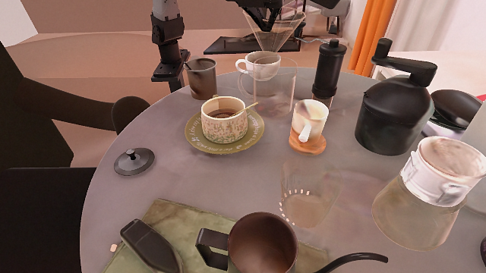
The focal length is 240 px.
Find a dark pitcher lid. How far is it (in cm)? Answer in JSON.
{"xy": [137, 161], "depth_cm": 45.4}
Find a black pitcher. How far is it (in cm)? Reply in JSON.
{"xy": [247, 251], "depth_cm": 32.1}
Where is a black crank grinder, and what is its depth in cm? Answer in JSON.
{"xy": [407, 111], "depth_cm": 39.9}
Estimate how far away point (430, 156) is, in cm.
31.1
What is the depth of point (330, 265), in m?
0.25
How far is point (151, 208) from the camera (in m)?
0.38
